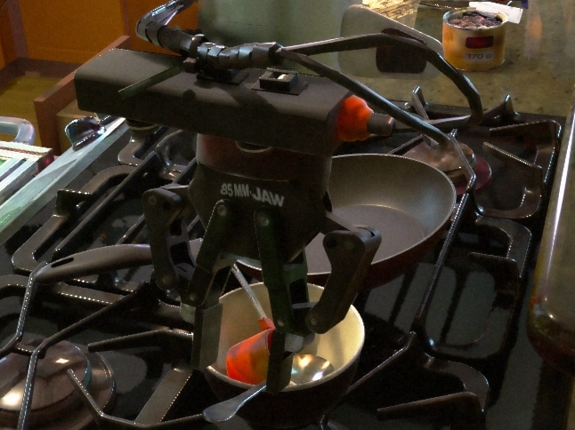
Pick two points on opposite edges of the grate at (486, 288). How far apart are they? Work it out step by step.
True size ≈ 7.6 cm
Edge pixels: (433, 269), (518, 300)
Size in pixels = √((518 − 433)² + (300 − 269)²) = 90 px
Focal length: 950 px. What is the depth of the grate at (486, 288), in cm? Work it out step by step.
Distance = focal length × true size / size in pixels = 950 × 7.6 / 90 = 80.2 cm
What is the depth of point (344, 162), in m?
0.883
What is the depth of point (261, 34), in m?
0.468
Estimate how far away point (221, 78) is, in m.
0.431
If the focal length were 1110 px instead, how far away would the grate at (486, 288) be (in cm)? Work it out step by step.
Distance = focal length × true size / size in pixels = 1110 × 7.6 / 90 = 93.7 cm
